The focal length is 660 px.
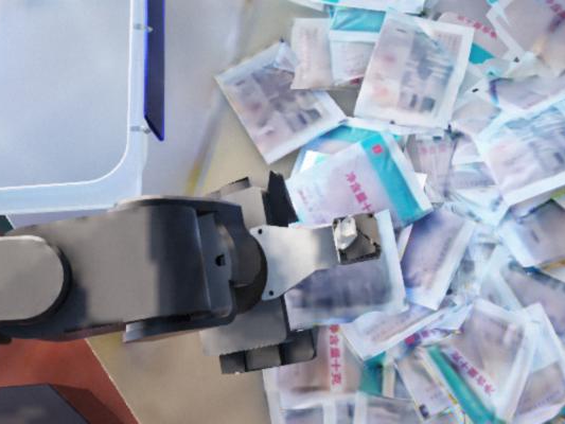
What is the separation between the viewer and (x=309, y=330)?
0.433 metres

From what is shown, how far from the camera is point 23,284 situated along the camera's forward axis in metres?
0.317

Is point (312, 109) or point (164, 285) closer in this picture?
point (164, 285)

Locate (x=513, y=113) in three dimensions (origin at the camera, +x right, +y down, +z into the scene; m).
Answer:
(0.197, -0.083, 0.561)

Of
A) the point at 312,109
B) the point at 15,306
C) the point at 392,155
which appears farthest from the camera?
the point at 312,109

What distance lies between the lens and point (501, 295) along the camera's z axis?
506mm

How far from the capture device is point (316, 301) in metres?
0.528

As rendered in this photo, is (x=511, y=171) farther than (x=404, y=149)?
No

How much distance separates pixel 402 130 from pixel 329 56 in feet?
0.338

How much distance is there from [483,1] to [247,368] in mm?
407

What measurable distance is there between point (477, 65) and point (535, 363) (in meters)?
0.268

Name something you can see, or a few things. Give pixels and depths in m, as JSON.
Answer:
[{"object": "packet", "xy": [434, 70], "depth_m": 0.578}]

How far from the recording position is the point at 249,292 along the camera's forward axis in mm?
403

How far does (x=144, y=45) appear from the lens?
512mm

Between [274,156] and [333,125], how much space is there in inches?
2.36

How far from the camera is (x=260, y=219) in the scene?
42.5 centimetres

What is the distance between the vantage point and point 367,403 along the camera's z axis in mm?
498

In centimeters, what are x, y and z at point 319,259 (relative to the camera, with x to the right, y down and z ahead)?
(2.3, 2.9, 40.0)
